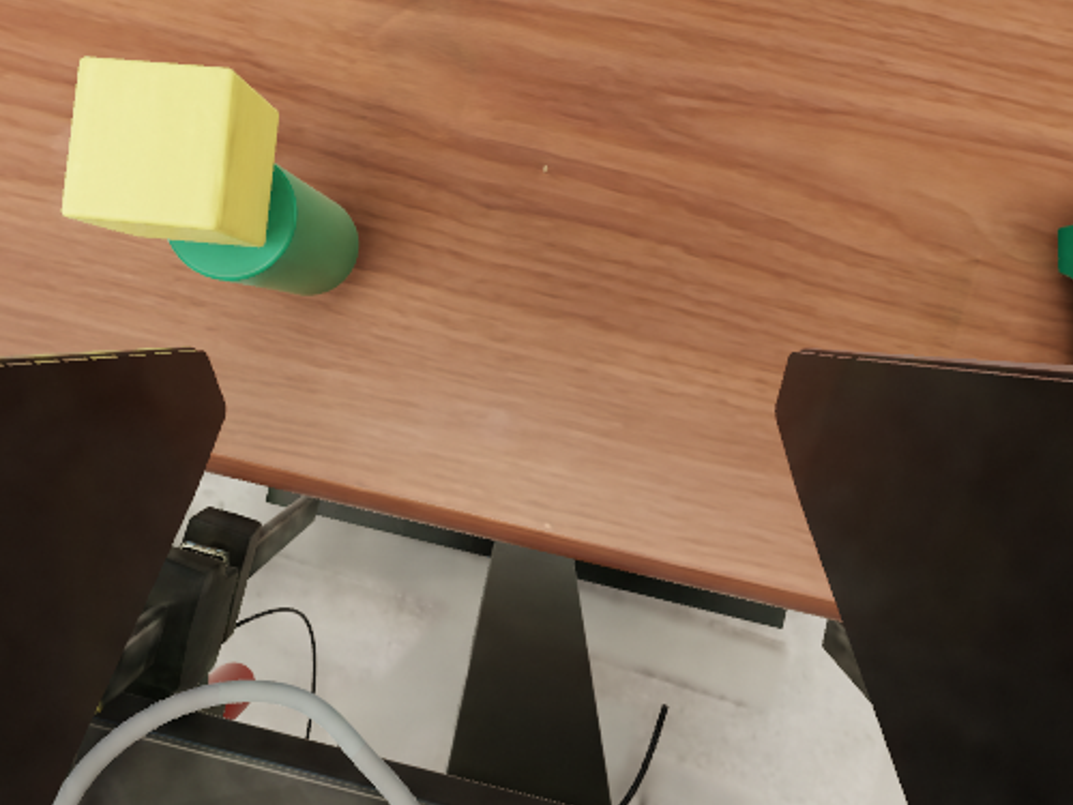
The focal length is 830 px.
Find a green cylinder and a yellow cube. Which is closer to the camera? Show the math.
Green cylinder: at (295, 241), depth ≈ 18.2 cm
Yellow cube: at (142, 170), depth ≈ 15.1 cm
Comparison: 15.1 < 18.2
Answer: yellow cube
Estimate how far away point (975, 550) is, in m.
0.063
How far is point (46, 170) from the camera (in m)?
0.243
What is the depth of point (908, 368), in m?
0.072
